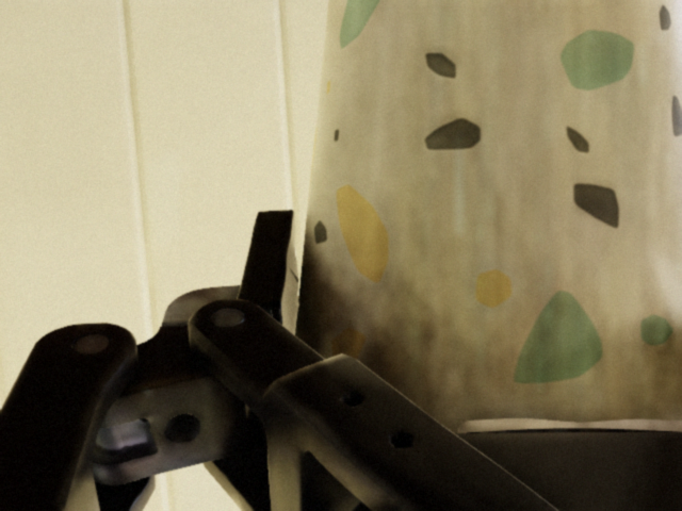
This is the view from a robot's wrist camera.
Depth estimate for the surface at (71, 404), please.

9.8 centimetres

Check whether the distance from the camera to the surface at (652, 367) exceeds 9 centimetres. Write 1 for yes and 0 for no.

1

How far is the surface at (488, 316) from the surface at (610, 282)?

1.9 centimetres

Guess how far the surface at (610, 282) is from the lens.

12.0 centimetres

